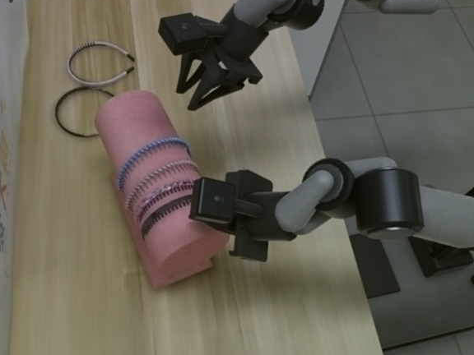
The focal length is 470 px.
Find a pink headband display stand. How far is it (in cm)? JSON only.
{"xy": [168, 254], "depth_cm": 62.5}
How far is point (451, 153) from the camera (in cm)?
188.9
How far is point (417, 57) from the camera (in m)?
2.132
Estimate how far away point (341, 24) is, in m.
2.199
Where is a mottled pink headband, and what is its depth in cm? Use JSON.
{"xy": [163, 188], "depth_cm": 64.9}
